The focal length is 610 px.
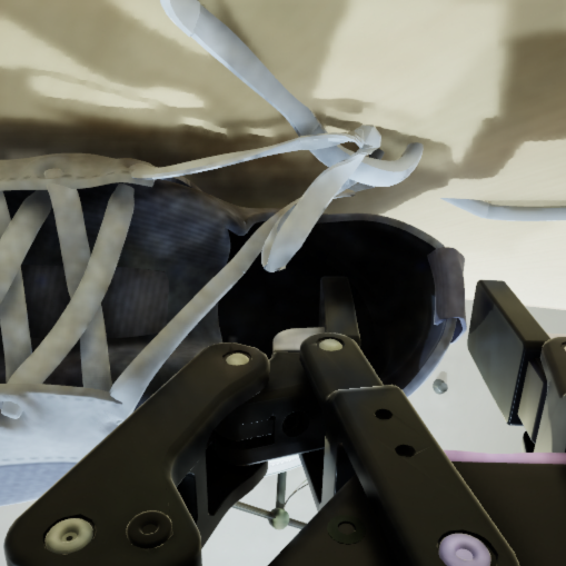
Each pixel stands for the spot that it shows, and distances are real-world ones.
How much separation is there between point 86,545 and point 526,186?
140 mm

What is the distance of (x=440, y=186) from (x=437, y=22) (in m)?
0.08

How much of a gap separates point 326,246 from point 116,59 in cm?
10.5

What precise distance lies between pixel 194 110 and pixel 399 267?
0.08 meters

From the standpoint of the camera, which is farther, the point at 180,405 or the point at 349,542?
the point at 180,405

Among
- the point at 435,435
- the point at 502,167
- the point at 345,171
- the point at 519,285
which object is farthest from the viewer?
the point at 435,435

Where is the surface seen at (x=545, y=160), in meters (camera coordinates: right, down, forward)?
(0.062, -0.029, 0.144)

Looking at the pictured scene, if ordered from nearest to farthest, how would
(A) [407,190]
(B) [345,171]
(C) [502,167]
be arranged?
(B) [345,171], (C) [502,167], (A) [407,190]

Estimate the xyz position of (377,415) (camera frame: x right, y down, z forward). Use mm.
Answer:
(15, 20, 95)

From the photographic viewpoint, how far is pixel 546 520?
3.28 inches

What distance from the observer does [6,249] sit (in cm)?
12.7

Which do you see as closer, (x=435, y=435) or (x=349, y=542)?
(x=349, y=542)

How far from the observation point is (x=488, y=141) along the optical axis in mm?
133

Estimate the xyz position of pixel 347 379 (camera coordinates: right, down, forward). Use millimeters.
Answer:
(12, 17, 110)

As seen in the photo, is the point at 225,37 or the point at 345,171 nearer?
the point at 225,37

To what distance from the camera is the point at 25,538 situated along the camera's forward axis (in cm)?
7.6

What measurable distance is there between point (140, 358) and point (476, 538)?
0.07m

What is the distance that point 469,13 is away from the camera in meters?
0.09

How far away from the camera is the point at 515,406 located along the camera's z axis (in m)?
0.14

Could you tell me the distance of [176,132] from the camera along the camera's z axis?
0.14m

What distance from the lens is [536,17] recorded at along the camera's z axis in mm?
85

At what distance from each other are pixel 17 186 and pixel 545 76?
104 mm

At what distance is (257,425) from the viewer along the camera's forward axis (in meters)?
0.12
